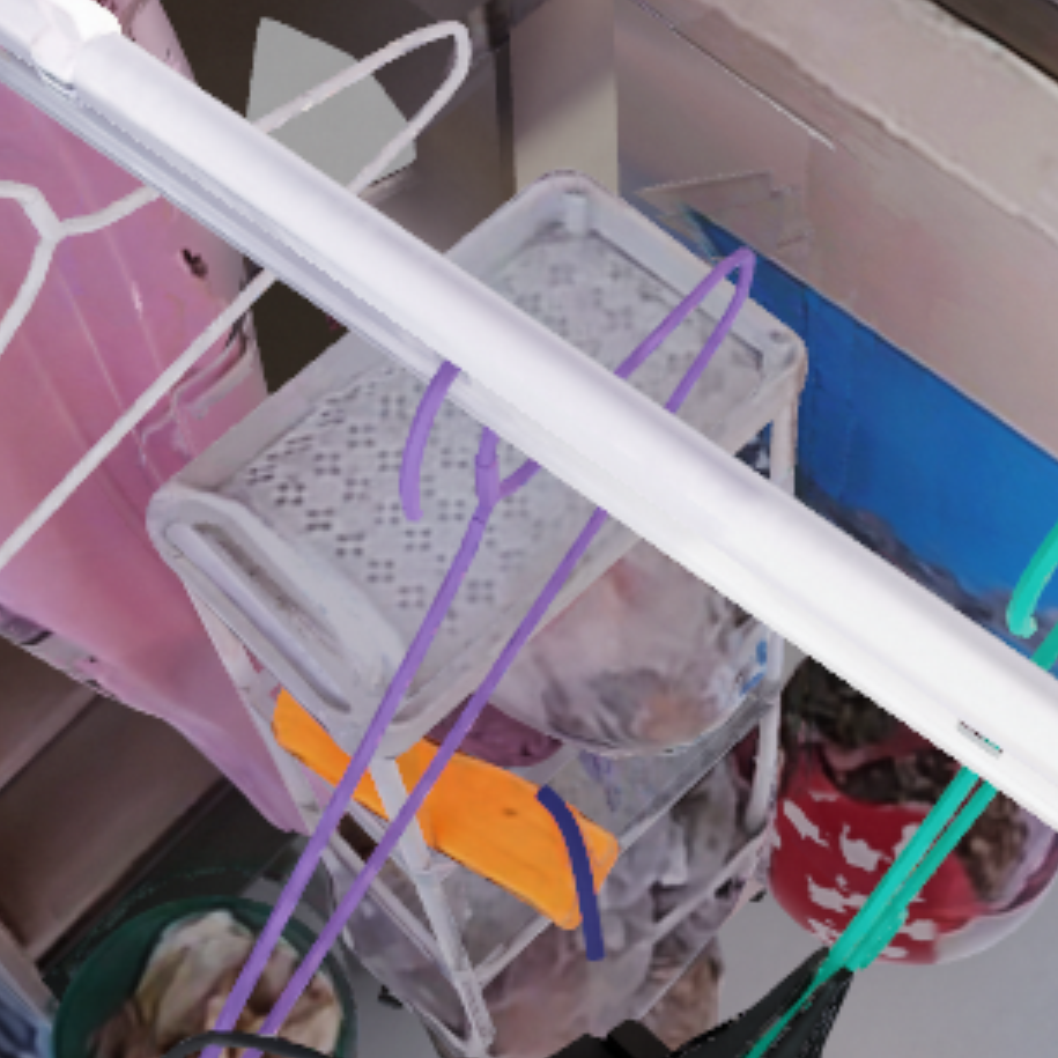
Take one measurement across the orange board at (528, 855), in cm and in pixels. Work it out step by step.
Real size ≈ 6.5 cm
Edge pixels: (503, 891), (565, 805)
Apparent size = √((565 − 503)² + (891 − 805)²) = 106 px
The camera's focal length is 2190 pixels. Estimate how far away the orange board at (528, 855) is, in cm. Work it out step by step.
Depth = focal length × real size ÷ apparent size = 2190 × 6.5 ÷ 106 = 134.3 cm
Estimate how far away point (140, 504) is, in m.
1.31
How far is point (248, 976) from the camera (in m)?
0.73
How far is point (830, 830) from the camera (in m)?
2.05
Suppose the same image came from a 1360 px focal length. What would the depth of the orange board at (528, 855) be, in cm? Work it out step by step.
Depth = focal length × real size ÷ apparent size = 1360 × 6.5 ÷ 106 = 83.4 cm
